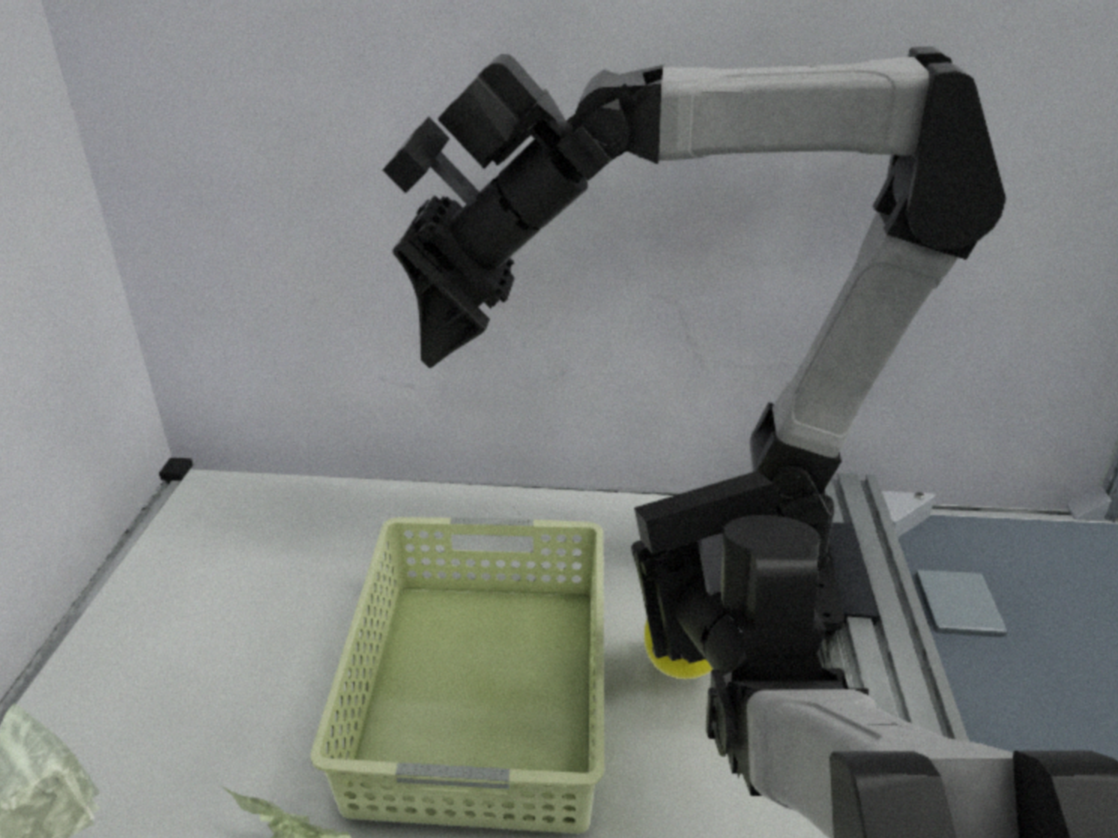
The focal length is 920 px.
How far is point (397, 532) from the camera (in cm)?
88.8
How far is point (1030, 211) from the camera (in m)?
0.85
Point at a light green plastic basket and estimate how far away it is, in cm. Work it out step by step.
Pixel: (498, 688)
Edge pixels: (338, 666), (603, 678)
Apparent span = √((603 - 338)² + (678 - 666)²) = 265 px
Real span ≈ 21.0 cm
Depth = focal length · real span / apparent span = 920 · 21.0 / 265 = 72.9 cm
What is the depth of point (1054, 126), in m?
0.81
